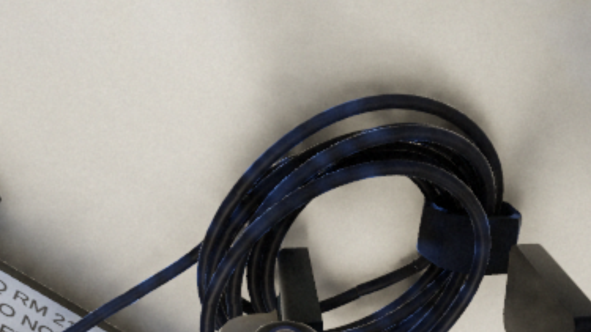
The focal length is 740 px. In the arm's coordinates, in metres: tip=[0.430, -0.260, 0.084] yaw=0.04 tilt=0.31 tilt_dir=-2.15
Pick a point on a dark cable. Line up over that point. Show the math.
Dark cable: at (114, 304)
Where the gripper would land: (405, 199)
Gap right in the image ≈ -0.072 m
Gap up in the image ≈ -0.018 m
Image right, in the arm's axes = (cos(yaw), sin(yaw)) = (cos(0.04), sin(0.04)) = (0.999, 0.040)
Image up, in the arm's axes = (-sin(yaw), cos(yaw)) = (-0.040, 0.999)
Move = gap right × image right + gap up × image up = -0.072 × (0.999, 0.040) + (-0.018) × (-0.040, 0.999) = (-0.071, -0.021) m
Target = tip + move = (0.430, -0.260) + (-0.071, -0.021) = (0.359, -0.281) m
Length of the move = √((-0.071)² + (-0.021)²) = 0.074 m
Already lined up (within 0.02 m)? 0.074 ≥ 0.02, so no
